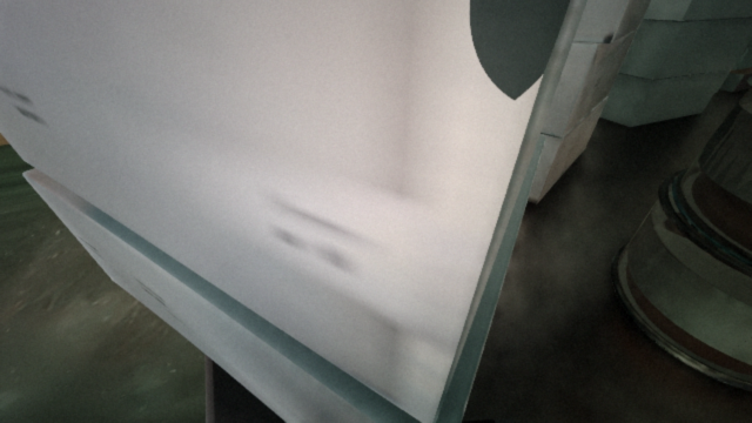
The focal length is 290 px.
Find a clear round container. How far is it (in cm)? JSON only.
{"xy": [699, 323], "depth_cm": 14.5}
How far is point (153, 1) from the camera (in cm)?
2.6
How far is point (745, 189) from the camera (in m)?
0.127
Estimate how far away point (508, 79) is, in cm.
13.5
